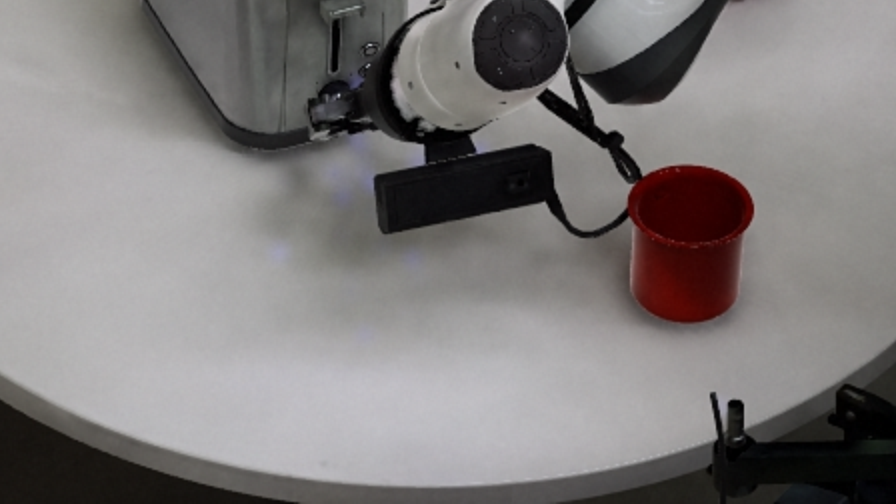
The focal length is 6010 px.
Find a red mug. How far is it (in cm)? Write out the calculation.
Pixel: (705, 203)
Edges: (691, 164), (691, 323)
Span in the image = 323 - 164 = 159 px
Real span ~ 11.7 cm
Distance from the camera = focal length * real span / span in the image = 6010 * 11.7 / 159 = 442.2 cm
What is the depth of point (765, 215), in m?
4.485
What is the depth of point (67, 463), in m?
5.358
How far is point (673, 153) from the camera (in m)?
4.539
